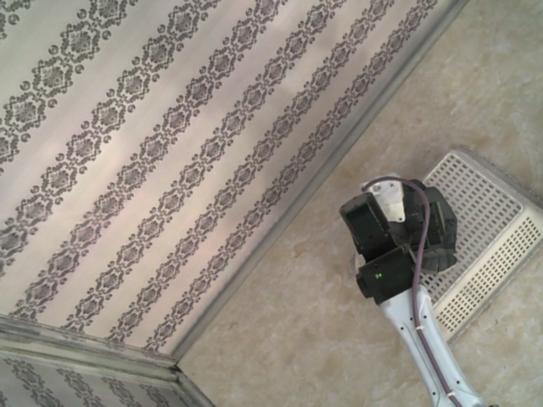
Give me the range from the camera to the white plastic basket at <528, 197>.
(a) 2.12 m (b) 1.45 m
(b) 1.45 m

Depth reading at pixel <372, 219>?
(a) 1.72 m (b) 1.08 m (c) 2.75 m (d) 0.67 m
(b) 1.08 m

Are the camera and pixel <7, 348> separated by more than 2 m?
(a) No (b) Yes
(a) No

